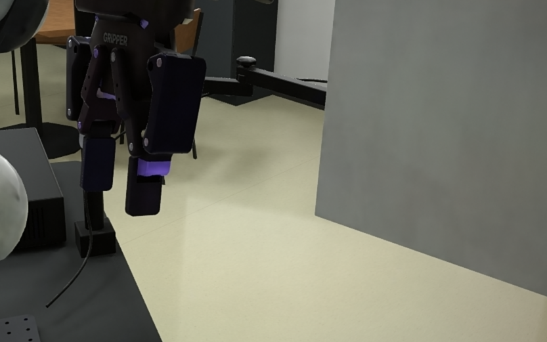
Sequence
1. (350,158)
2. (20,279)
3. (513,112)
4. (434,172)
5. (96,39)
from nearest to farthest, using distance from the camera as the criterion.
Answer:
(513,112), (434,172), (350,158), (96,39), (20,279)

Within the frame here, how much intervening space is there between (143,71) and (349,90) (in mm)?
126

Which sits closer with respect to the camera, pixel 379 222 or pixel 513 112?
pixel 513 112

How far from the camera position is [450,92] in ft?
1.206

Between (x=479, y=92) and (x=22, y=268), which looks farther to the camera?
(x=22, y=268)

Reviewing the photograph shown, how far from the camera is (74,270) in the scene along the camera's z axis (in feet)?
3.932

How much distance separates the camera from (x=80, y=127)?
49.1 centimetres

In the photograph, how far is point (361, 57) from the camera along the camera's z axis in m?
0.390

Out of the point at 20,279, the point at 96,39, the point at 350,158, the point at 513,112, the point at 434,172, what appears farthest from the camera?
the point at 20,279

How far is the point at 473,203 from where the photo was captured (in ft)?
1.244

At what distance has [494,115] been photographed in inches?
14.09

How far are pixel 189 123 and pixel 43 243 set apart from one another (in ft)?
3.005

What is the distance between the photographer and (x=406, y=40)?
37.3cm

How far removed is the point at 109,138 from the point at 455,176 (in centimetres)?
24.5

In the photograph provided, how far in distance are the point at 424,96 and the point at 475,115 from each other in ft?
0.095

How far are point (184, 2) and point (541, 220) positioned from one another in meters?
0.244

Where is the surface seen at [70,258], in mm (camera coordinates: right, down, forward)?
(-347, 151, 1230)

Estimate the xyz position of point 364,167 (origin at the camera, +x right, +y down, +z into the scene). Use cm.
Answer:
(5.2, -0.2, 41.1)

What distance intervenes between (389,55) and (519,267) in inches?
5.21

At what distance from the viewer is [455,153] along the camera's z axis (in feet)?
1.235

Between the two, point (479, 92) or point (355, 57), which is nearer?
point (479, 92)

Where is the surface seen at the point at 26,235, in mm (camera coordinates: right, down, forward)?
(-424, 112, 1236)

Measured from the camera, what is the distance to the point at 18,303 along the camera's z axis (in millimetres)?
1103
